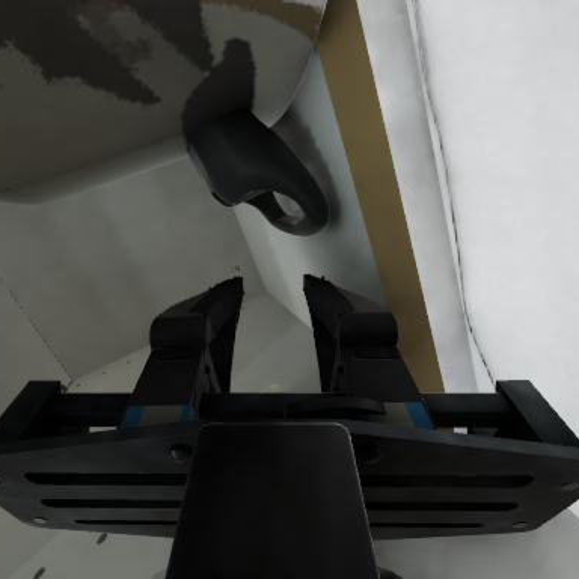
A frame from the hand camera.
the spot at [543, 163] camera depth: 13.9 inches
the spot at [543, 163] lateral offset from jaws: Right: 12.7 inches
